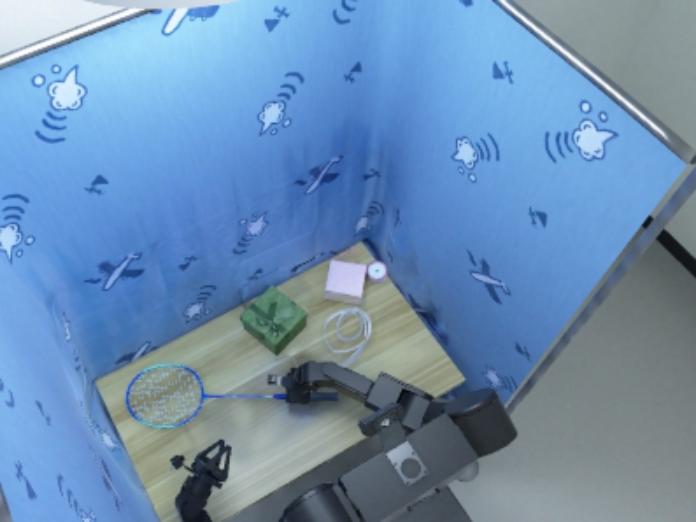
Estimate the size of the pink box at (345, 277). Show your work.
Physical size ≈ 13.7 cm
Opposite edges: (341, 302), (348, 263)
Apparent size = sqrt((348 - 341)^2 + (302 - 263)^2) = 40 px
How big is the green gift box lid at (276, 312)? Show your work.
Physical size ≈ 16.0 cm
Opposite edges: (256, 334), (290, 299)
Apparent size = sqrt((290 - 256)^2 + (334 - 299)^2) = 49 px
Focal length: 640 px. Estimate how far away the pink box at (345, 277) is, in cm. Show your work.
Distance = focal length * physical size / apparent size = 640 * 13.7 / 40 = 219.2 cm
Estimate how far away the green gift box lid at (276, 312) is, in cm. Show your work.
Distance = focal length * physical size / apparent size = 640 * 16.0 / 49 = 209.0 cm
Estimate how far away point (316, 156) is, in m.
1.750
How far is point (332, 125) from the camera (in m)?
1.682
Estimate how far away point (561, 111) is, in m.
1.138
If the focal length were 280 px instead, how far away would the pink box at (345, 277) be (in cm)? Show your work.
Distance = focal length * physical size / apparent size = 280 * 13.7 / 40 = 95.9 cm
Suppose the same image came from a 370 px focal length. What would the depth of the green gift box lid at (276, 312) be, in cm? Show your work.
Distance = focal length * physical size / apparent size = 370 * 16.0 / 49 = 120.8 cm
